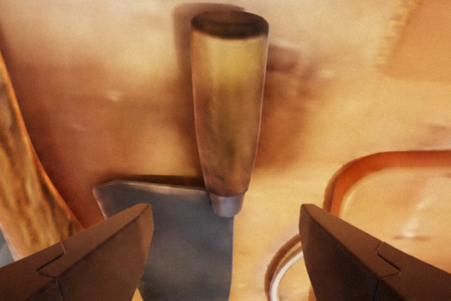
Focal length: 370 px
How should I move — left/right, up/down — so the gripper aims at the spot at (374, 28)?
5.9 centimetres to the right, 5.1 centimetres up
How far left/right, up/down and in/out from the fingertips is the spot at (305, 129)?
3.7 centimetres to the right, 0.3 centimetres up, 6.3 centimetres forward
would 8.7 centimetres of forward travel leave the gripper short of the spot at (374, 28)
(yes/no)
no
Compute the x-y correction (gripper frame, no approach) needed to point the gripper at the spot at (255, 97).
1.0 centimetres to the right, 2.9 centimetres up
